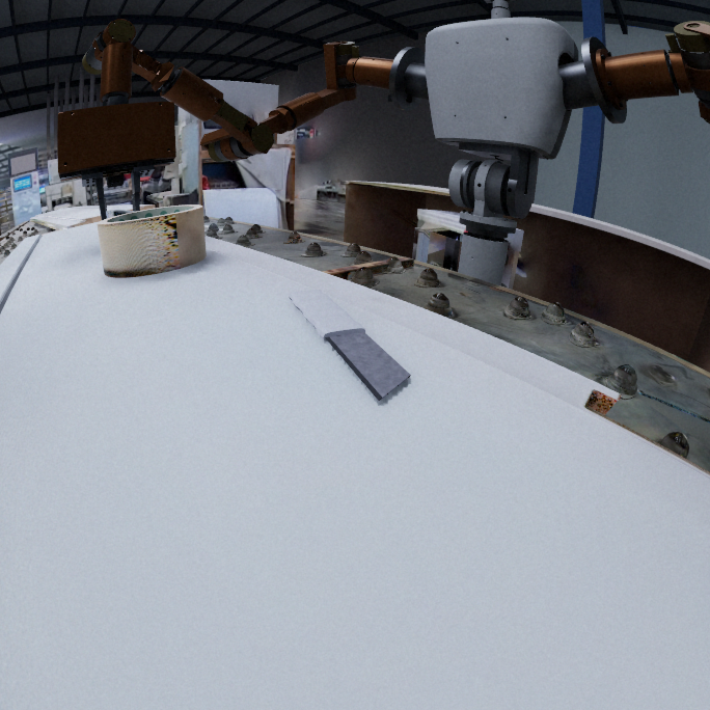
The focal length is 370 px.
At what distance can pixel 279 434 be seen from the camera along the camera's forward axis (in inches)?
3.94

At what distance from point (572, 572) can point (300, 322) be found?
5.75 inches

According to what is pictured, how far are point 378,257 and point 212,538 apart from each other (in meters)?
0.516

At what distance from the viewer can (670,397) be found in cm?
22.9

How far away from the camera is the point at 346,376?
0.426 ft

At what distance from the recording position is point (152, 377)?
0.121 meters

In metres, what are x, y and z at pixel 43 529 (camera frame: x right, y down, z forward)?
(-0.075, 0.042, 0.058)

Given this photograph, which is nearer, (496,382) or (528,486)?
(528,486)

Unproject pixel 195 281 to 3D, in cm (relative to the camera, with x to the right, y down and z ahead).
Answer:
(-10.5, -4.9, 22.4)

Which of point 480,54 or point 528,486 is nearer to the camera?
point 528,486

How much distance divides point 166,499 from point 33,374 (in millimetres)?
105

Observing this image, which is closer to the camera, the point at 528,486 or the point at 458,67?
the point at 528,486

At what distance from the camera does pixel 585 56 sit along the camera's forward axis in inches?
14.50

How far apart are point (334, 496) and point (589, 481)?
0.072 metres

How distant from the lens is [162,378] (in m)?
0.121

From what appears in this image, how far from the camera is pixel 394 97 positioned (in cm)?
68.4

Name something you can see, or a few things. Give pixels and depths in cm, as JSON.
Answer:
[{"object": "flat rectangular strip", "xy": [329, 324], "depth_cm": 15.9}, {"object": "beige masking tape roll", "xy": [132, 235], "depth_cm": 22.3}]

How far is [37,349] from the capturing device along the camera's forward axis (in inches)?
5.29
